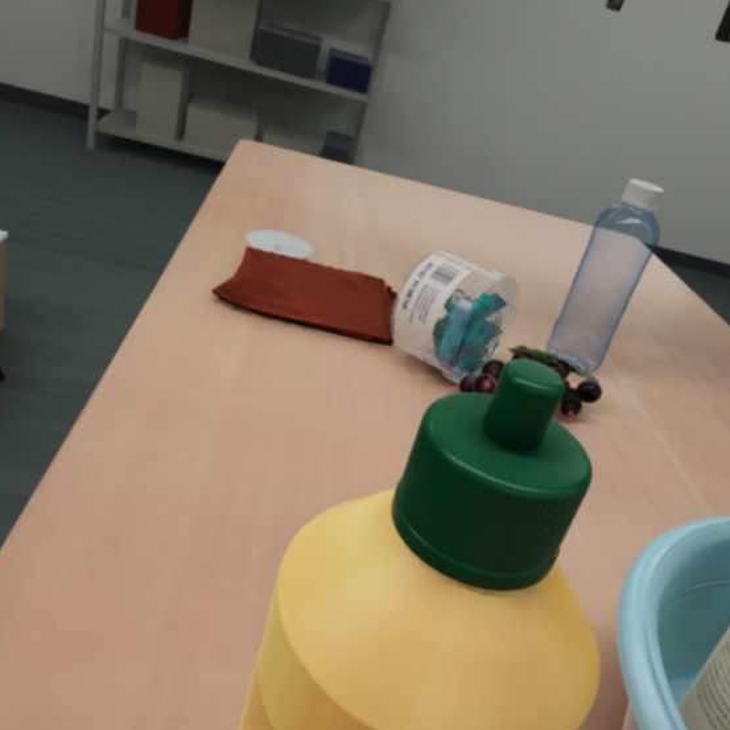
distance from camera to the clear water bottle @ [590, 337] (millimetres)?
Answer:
691 mm
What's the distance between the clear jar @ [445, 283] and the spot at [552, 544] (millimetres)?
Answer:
496 mm
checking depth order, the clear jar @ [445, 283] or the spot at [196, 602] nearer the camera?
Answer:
the spot at [196, 602]
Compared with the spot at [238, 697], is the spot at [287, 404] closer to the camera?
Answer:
no
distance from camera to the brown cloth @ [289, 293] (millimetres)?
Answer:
693 mm
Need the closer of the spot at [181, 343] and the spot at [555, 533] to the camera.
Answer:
the spot at [555, 533]
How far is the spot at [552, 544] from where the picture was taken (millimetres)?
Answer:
112 mm
